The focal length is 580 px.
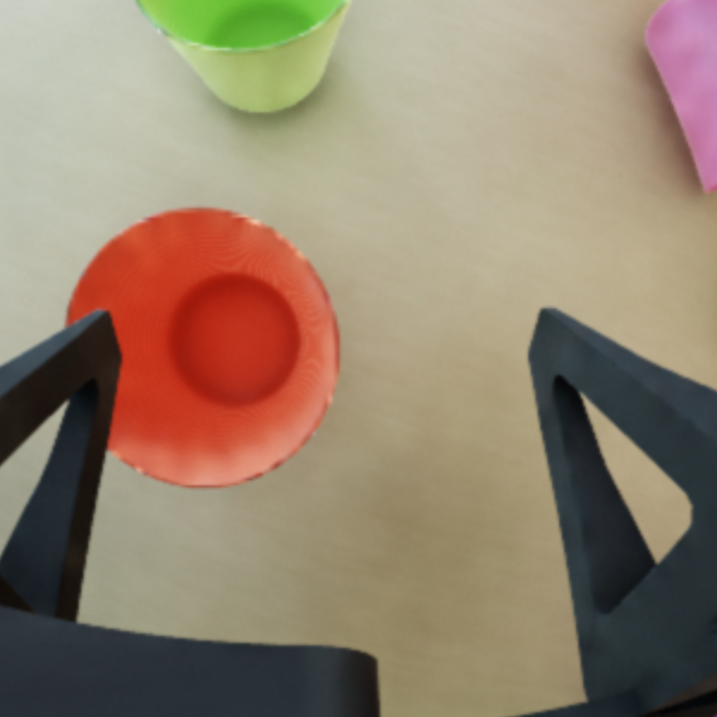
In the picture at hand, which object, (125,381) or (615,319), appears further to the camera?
(615,319)

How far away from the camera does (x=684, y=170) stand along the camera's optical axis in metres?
0.249

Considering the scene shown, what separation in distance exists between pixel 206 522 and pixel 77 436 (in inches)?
5.88

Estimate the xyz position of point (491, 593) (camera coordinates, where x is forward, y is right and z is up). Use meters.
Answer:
(0.254, 0.061, -0.111)

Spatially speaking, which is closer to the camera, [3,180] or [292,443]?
[292,443]

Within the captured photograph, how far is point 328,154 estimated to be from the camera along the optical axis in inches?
9.23

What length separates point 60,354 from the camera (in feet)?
0.294

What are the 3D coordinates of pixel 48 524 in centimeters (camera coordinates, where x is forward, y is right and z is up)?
(9.5, -5.5, -3.4)

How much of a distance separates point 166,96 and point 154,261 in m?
0.100

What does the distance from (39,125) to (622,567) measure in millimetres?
273

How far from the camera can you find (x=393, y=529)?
0.247m

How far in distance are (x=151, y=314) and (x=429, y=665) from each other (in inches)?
8.01

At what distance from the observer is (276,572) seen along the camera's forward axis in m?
0.245

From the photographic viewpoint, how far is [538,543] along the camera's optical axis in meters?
0.254

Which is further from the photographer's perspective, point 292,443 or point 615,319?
point 615,319

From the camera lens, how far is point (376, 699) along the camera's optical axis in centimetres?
4.3

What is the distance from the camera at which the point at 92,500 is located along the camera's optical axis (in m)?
0.105
